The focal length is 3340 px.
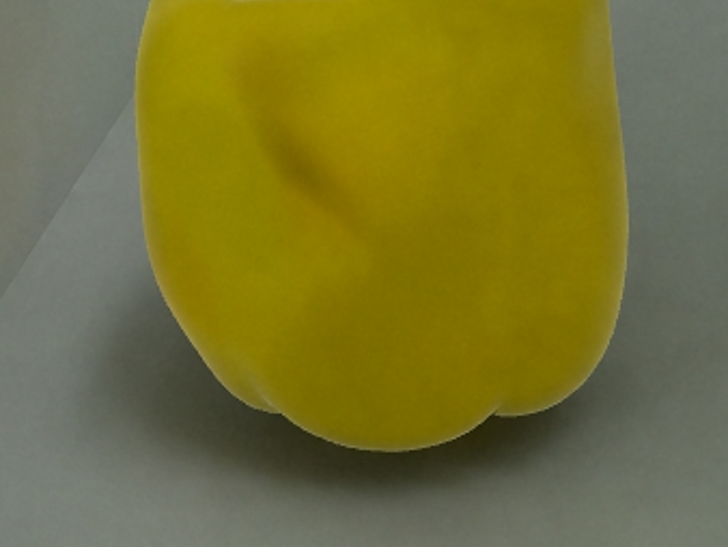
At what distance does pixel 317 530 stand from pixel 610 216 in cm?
6.2

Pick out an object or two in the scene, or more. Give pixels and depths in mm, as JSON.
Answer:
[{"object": "yellow pepper", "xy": [306, 216], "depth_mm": 457}]

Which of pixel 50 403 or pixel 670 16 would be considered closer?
pixel 50 403

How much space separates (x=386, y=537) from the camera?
0.48 m

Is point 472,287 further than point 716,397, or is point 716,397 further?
point 716,397

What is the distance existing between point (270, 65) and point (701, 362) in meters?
0.10

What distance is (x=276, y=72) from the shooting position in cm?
45.0

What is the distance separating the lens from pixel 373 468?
1.618ft

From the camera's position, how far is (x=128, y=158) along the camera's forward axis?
57.5cm

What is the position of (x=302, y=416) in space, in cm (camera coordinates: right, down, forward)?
(-0.9, 2.1, 48.1)

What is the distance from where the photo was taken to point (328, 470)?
0.49m

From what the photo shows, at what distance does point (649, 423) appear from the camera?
504 mm

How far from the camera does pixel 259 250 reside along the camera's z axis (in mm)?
463

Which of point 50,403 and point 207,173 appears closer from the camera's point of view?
point 207,173

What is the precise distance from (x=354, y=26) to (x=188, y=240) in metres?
0.04

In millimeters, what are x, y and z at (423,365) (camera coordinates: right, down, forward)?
(8, 13, 469)

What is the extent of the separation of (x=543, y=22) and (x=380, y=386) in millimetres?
57

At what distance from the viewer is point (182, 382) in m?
0.51
